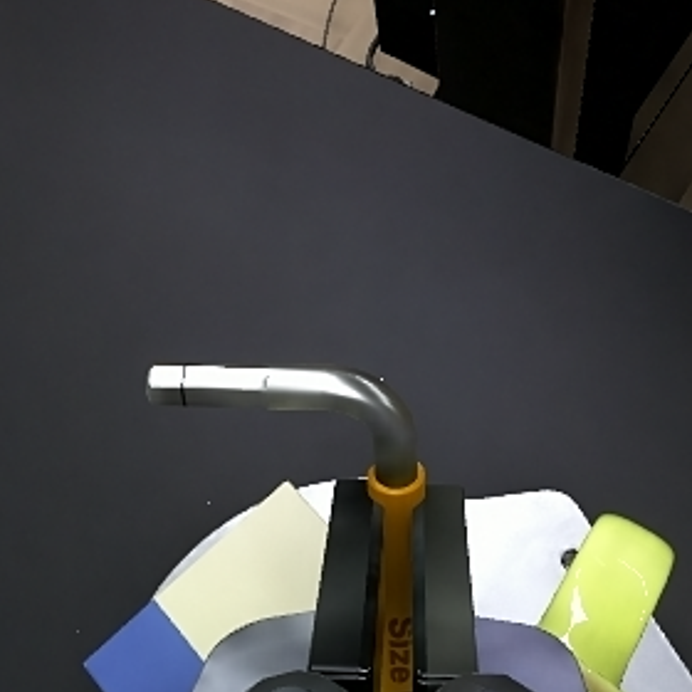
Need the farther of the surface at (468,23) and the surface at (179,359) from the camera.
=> the surface at (468,23)
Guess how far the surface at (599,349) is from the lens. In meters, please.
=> 0.360 m
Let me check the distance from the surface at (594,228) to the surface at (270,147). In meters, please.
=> 0.136 m
